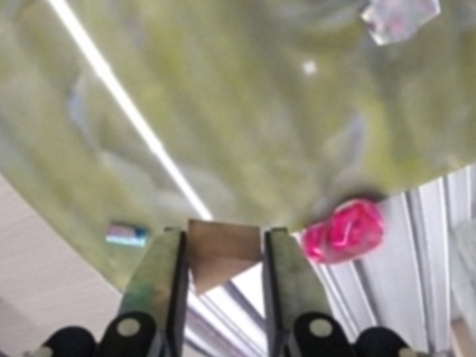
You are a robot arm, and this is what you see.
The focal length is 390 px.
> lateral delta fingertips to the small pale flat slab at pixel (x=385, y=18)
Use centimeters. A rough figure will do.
right 6 cm
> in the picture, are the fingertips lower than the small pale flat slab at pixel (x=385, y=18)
yes
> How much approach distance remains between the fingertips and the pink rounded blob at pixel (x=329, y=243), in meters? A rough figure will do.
0.06 m
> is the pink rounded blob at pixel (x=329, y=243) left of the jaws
no
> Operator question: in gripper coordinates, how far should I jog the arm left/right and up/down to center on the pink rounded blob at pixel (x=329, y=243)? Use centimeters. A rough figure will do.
right 5 cm, then down 5 cm
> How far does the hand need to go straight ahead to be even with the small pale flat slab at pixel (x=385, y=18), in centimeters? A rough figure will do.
5 cm
